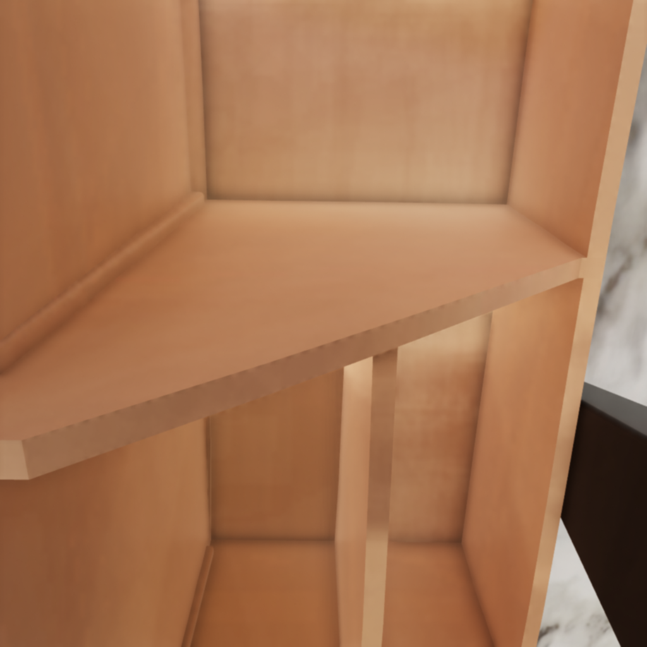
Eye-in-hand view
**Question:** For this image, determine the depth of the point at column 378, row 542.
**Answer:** 0.072 metres

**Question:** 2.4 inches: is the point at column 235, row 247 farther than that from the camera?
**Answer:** yes

